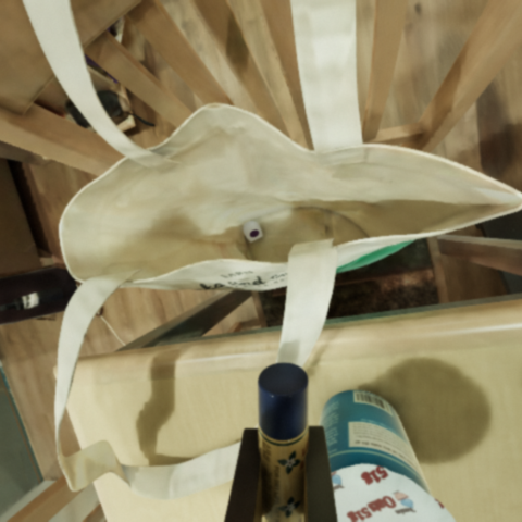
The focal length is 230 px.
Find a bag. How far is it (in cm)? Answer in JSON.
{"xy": [297, 202], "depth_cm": 47.6}
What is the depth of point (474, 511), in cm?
20.4
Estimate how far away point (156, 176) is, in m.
0.235
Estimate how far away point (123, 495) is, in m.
0.297
